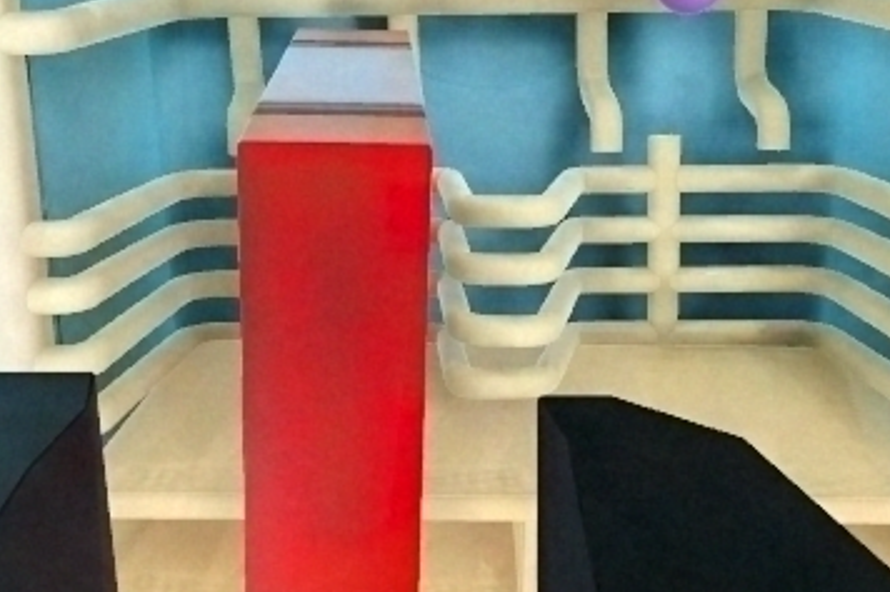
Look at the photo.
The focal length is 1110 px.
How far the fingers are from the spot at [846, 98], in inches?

4.9 in

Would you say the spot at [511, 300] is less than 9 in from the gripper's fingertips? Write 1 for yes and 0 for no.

1

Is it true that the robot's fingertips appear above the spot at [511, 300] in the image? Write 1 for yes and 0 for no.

0

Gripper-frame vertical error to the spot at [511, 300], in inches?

0.8 in down

